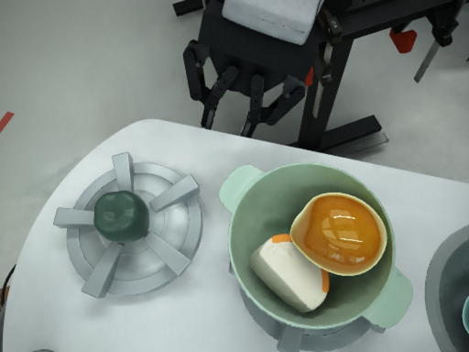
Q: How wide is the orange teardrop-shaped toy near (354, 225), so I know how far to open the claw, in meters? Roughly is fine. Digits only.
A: 0.06
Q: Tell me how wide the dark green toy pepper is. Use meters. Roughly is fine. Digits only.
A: 0.04
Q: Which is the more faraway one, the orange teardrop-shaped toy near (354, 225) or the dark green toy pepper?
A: dark green toy pepper
